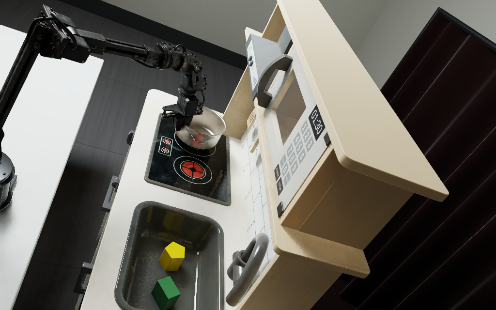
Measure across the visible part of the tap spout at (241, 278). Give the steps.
Actual size ≈ 12.1 cm
Edges: (228, 305), (264, 233)
Size in pixels = sqrt((264 - 228)^2 + (305 - 233)^2) = 80 px
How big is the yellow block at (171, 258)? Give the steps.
Actual size ≈ 5.4 cm
Edges: (165, 271), (179, 244)
Size in pixels = sqrt((179 - 165)^2 + (271 - 244)^2) = 30 px
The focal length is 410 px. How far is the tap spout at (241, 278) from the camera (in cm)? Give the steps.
Depth = focal length * actual size / size in pixels = 410 * 12.1 / 80 = 62.0 cm
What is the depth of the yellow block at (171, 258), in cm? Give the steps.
Depth = focal length * actual size / size in pixels = 410 * 5.4 / 30 = 73.8 cm
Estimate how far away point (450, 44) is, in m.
1.49
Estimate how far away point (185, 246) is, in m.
0.84
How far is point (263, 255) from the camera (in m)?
0.62
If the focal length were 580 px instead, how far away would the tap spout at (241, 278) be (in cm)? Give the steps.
Depth = focal length * actual size / size in pixels = 580 * 12.1 / 80 = 87.7 cm
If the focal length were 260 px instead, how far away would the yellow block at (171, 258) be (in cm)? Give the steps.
Depth = focal length * actual size / size in pixels = 260 * 5.4 / 30 = 46.8 cm
